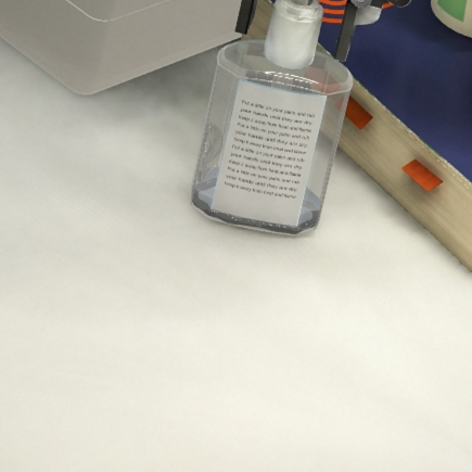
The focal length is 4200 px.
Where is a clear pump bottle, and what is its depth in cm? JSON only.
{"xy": [263, 182], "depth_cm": 229.9}
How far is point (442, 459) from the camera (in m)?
2.19
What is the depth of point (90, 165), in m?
2.34
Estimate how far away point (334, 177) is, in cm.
238.0
